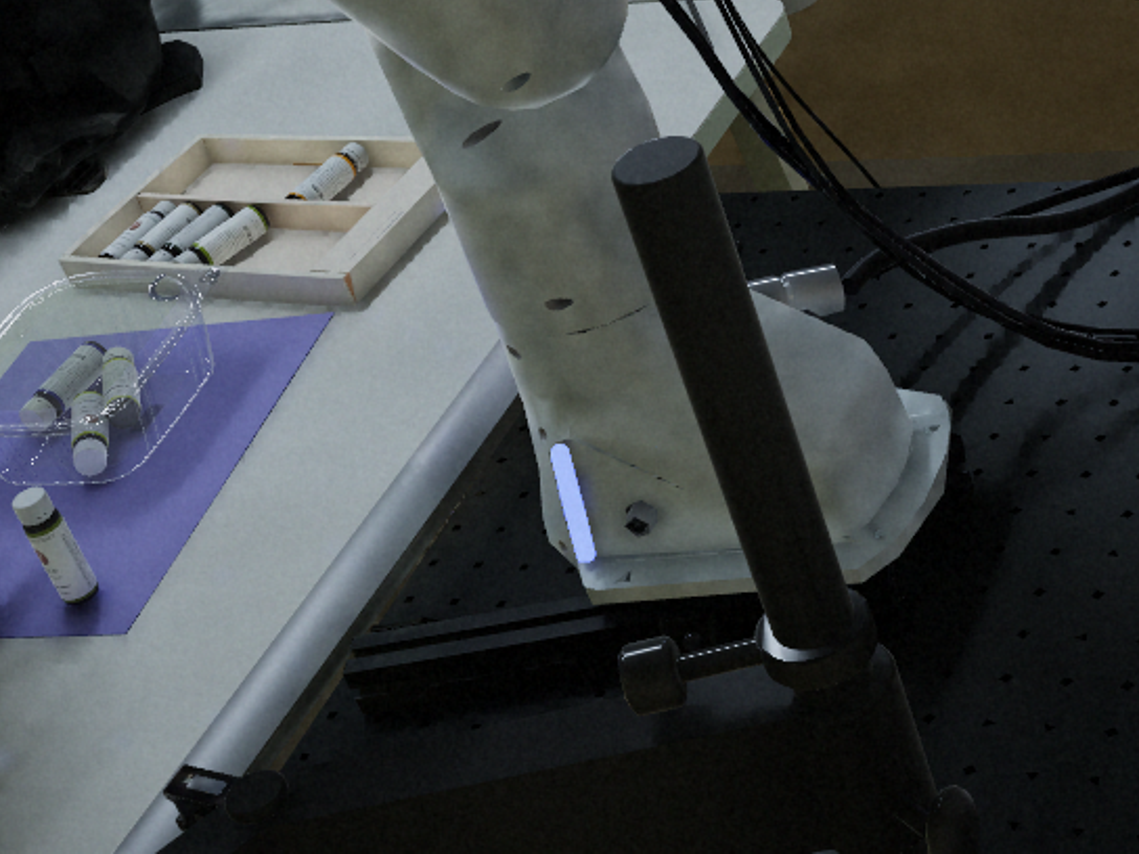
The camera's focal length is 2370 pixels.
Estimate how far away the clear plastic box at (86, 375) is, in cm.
160.3
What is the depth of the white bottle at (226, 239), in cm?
183.7
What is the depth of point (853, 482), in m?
1.163
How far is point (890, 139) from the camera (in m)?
3.155
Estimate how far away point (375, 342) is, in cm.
162.4
